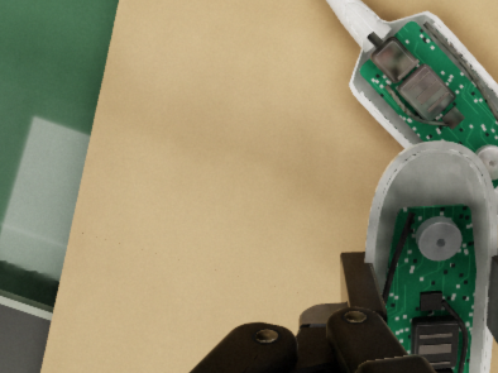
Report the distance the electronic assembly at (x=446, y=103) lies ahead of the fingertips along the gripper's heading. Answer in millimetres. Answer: 31 millimetres
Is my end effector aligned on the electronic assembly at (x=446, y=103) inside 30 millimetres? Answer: no
